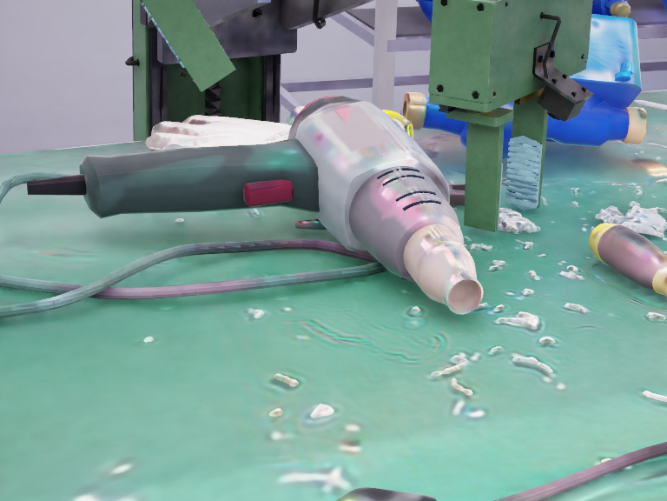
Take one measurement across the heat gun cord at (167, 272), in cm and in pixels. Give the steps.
Physical size ≈ 21.8 cm
Edge pixels: (22, 289), (358, 251)
Size in the image = √((358 − 22)² + (289 − 251)²) = 338 px
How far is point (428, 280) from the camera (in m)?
1.02
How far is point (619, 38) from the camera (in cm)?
130.7
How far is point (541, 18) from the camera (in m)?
1.14
